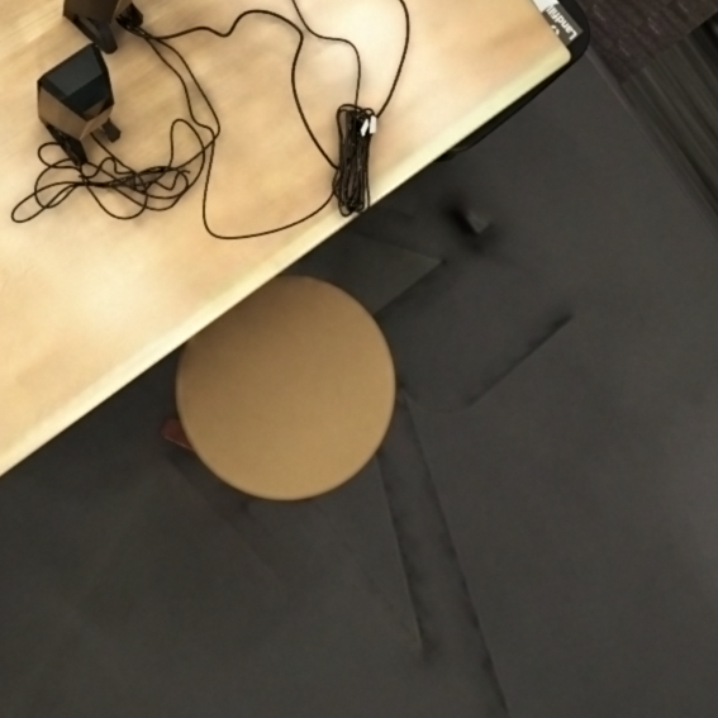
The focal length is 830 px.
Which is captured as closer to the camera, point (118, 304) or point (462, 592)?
point (118, 304)

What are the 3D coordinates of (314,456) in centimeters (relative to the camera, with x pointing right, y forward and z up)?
(-6.8, 124.4, -14.2)

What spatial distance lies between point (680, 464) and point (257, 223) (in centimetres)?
162.9

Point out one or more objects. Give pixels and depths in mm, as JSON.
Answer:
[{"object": "stool", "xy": [294, 436], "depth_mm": 1236}, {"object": "tangled speaker cable", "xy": [371, 128], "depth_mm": 909}]

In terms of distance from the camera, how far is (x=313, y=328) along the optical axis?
1246 mm

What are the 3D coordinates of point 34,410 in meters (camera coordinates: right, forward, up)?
(-0.333, 0.831, -0.054)

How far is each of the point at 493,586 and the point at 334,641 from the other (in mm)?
396

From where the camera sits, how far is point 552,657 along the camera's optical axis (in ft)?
6.837

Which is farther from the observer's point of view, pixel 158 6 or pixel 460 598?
pixel 460 598

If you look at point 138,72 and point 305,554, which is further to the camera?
point 305,554

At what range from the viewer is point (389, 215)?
1.982m

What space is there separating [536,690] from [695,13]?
5.811ft

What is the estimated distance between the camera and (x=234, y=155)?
0.898 m

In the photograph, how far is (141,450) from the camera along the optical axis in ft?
5.919

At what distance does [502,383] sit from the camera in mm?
2060

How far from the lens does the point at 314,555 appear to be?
1.917m

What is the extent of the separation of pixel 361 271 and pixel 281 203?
3.451 feet

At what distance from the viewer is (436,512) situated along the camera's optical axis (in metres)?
2.004
